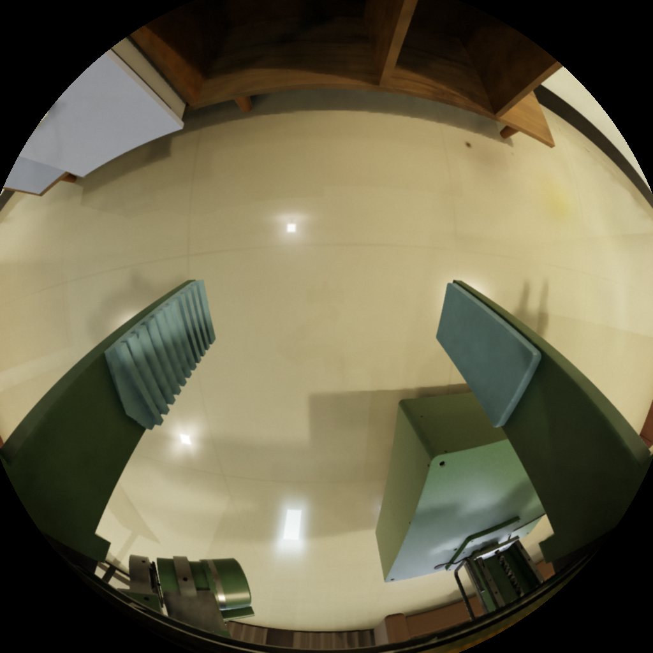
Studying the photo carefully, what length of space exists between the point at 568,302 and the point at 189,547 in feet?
6.031

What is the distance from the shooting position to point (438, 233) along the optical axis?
470 mm

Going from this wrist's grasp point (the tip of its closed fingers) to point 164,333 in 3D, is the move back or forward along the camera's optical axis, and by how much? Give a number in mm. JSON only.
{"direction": "back", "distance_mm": 28}

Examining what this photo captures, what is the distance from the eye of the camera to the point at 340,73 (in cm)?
29.3

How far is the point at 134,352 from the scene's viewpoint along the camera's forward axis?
0.138 feet

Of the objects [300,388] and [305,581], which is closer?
[300,388]

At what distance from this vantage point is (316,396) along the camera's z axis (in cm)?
53.1

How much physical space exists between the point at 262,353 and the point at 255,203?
328mm

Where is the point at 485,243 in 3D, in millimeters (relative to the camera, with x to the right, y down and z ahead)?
(381, -199, 472)

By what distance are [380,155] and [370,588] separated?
1.861 meters

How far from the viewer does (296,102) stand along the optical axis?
16.14 inches

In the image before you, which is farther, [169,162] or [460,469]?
[169,162]

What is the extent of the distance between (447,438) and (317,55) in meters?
0.780

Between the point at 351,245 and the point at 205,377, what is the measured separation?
1.476ft

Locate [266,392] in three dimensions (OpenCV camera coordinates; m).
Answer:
(-0.136, 0.151, 0.530)

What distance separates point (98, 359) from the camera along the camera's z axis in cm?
3.4

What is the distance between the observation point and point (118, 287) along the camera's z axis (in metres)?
0.484

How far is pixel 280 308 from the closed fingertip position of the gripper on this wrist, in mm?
427

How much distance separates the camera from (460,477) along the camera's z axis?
0.977 ft

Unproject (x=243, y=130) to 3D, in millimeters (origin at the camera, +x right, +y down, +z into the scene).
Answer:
(-197, -468, 423)

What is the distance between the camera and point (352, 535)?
2.076ft

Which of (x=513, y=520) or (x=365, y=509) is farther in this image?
(x=365, y=509)

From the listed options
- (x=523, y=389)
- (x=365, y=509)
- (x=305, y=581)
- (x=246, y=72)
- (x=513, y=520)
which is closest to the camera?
(x=523, y=389)

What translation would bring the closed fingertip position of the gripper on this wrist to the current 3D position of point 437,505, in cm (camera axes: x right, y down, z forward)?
(19.2, 31.5, 22.7)

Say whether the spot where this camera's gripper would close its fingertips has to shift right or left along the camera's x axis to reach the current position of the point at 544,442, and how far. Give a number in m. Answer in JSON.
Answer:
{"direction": "right", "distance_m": 0.046}

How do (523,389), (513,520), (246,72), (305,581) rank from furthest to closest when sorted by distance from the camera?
1. (305,581)
2. (513,520)
3. (246,72)
4. (523,389)

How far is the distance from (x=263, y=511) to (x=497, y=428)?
27.98 inches
